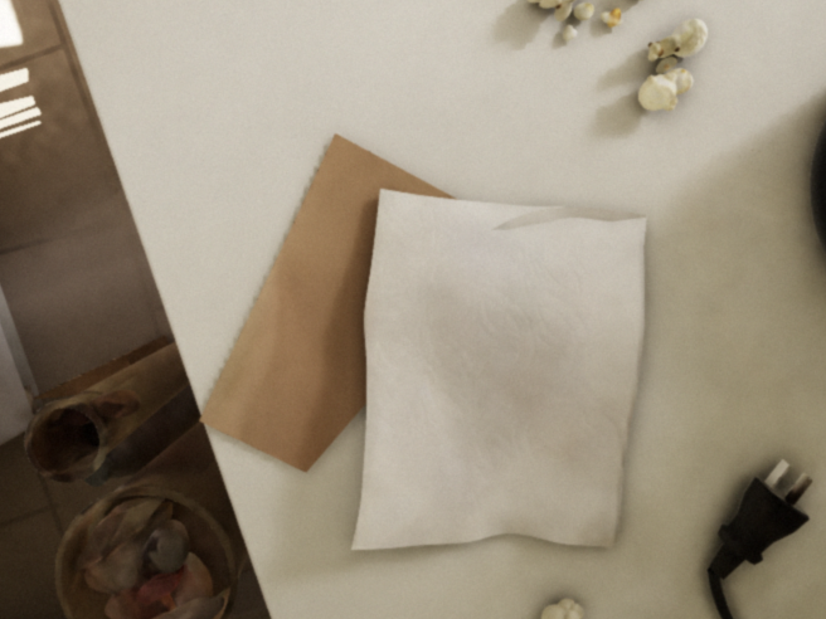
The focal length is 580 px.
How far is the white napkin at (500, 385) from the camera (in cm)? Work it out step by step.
Real size ≈ 17.1 cm
Endpoints: (492, 535), (510, 205)
Size in the image = √((510 - 492)² + (535 - 205)²) = 330 px
Distance from the camera = focal length · real size / size in the image = 580 · 17.1 / 330 = 30.1 cm
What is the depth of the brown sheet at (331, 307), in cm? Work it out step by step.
Real size ≈ 16.4 cm
Endpoints: (263, 452), (398, 167)
Size in the image = √((398 - 263)² + (452 - 167)²) = 315 px
Distance from the camera = focal length · real size / size in the image = 580 · 16.4 / 315 = 30.2 cm
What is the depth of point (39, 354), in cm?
107.1
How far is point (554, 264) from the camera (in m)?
0.288
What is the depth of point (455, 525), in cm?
29.4
